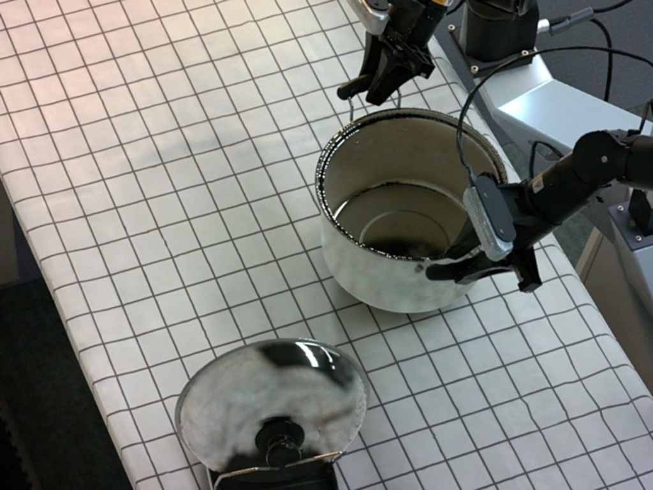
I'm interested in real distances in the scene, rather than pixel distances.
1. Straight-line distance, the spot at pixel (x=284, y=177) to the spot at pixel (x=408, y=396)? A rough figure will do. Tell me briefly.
I get 1 ft.
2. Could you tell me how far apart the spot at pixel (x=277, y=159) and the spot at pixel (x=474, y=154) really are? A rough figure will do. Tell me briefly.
Around 1 ft.
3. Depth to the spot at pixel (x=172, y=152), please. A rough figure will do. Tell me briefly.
About 9 ft.
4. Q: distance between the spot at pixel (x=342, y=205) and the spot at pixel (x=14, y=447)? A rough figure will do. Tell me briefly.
Close to 3 ft.
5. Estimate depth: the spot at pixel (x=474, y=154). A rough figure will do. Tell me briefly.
The camera is 8 ft from the spot at pixel (x=474, y=154).
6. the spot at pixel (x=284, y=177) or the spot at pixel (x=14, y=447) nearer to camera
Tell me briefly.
Should be the spot at pixel (x=284, y=177).
